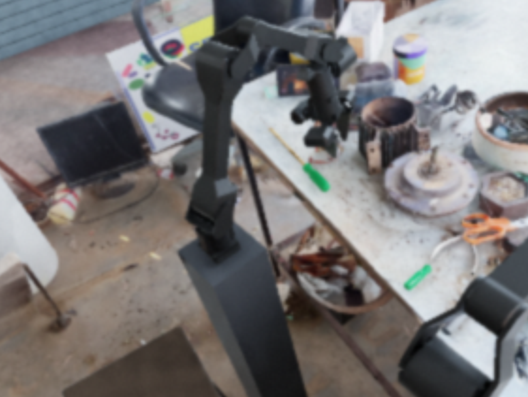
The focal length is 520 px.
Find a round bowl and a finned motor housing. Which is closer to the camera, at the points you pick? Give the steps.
Round bowl: pixel (515, 136), depth ≈ 111.8 cm
Finned motor housing: pixel (391, 117), depth ≈ 123.1 cm
Depths: 111.8 < 123.1
Closer: round bowl
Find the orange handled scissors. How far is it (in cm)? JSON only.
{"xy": [500, 224], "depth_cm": 102.5}
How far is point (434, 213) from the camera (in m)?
1.031
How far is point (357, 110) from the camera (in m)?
1.334
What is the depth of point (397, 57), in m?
1.356
